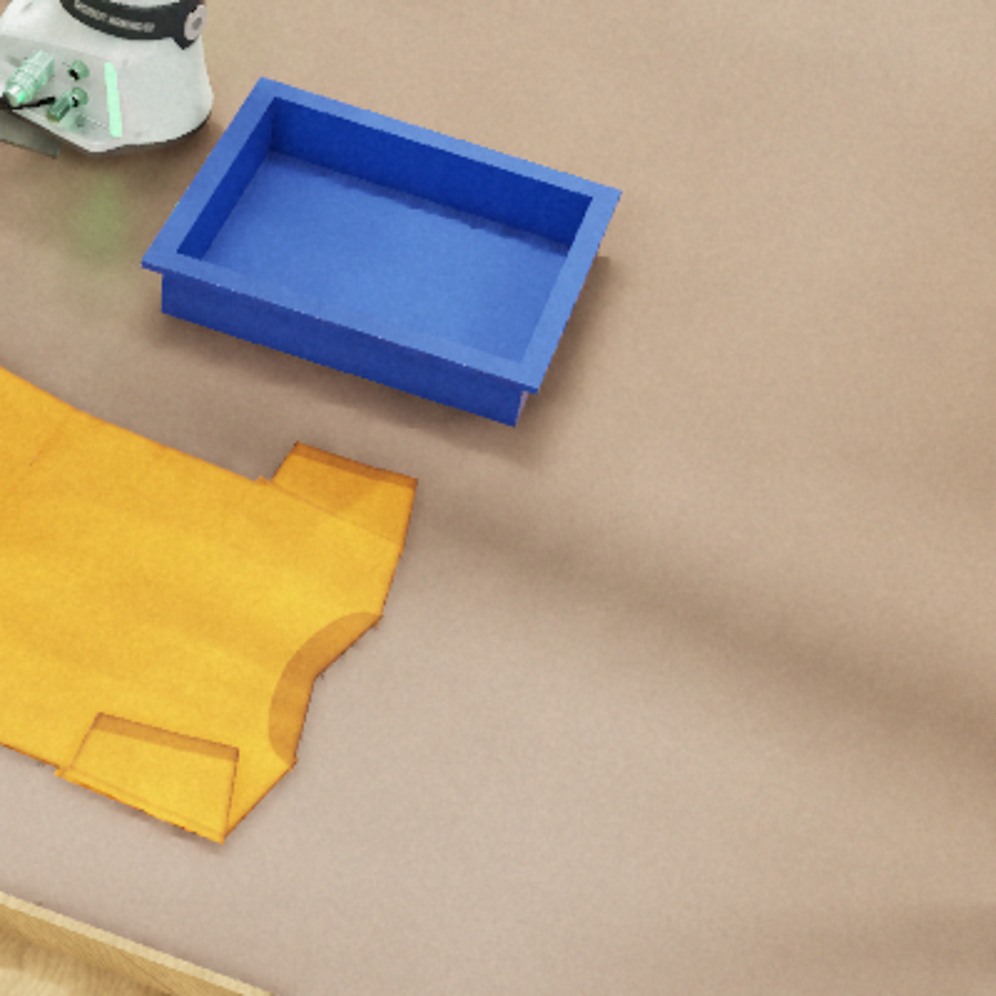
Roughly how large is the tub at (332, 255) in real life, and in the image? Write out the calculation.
Real size ≈ 35.0 cm
Edge pixels: (189, 185), (572, 310)
Size in the image = sqrt((572 - 189)^2 + (310 - 185)^2) = 403 px
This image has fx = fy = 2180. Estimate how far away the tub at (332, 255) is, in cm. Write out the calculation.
Distance from the camera = focal length * real size / size in the image = 2180 * 35.0 / 403 = 189.3 cm
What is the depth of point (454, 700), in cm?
165.6
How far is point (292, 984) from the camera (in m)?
1.476
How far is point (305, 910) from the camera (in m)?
1.515
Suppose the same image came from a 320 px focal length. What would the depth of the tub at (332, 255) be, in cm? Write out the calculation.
Distance from the camera = focal length * real size / size in the image = 320 * 35.0 / 403 = 27.8 cm
